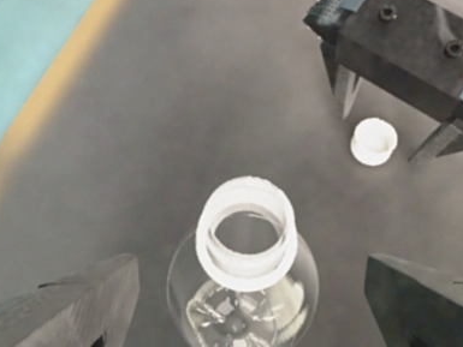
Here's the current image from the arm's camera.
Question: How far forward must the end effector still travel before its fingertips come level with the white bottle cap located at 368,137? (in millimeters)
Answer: 250 millimeters

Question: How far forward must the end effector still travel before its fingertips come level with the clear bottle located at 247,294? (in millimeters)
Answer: 22 millimeters

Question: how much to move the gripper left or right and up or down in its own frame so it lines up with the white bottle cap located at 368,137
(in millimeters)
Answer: 98 millimeters to the right, 60 millimeters down

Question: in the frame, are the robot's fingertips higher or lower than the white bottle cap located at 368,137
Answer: lower

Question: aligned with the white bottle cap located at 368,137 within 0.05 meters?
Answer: no

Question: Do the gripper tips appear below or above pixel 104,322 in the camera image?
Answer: above

